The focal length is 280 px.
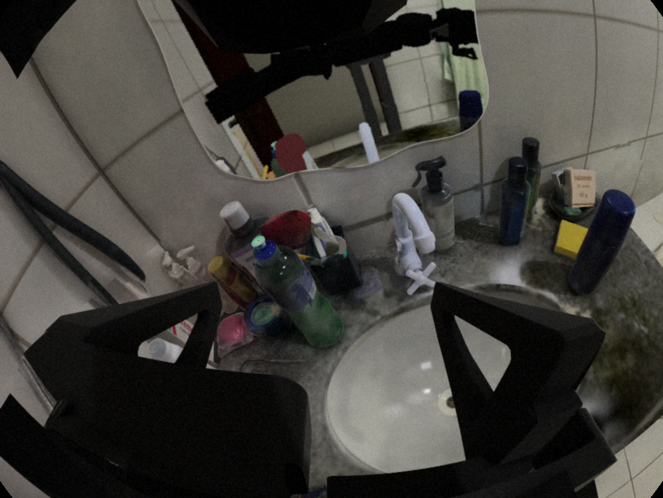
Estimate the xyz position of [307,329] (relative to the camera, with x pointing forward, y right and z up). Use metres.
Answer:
(0.371, -0.033, -0.110)

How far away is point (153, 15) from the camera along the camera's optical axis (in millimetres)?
201

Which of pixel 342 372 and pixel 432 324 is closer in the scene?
pixel 342 372

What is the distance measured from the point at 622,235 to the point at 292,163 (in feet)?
1.488

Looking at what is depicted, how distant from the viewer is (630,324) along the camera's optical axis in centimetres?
23.1

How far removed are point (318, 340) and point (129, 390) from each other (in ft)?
1.236

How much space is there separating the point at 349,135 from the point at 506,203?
254mm

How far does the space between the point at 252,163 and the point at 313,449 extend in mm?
404

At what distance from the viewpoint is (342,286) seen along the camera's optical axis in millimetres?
463

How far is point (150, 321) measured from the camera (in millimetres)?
70

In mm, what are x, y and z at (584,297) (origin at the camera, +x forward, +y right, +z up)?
(297, 386, -75)

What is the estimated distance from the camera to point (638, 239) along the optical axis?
0.959ft

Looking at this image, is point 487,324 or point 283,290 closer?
point 487,324

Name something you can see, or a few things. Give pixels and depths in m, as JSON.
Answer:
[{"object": "green bottle", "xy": [294, 276], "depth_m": 0.308}, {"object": "blue bottle", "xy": [513, 237], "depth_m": 0.393}, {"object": "dark toothbrush holder", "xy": [344, 275], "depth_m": 0.443}]

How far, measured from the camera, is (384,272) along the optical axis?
0.473 m

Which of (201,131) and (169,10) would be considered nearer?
(169,10)

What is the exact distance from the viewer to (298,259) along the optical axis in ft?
1.042

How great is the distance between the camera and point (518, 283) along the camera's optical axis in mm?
363
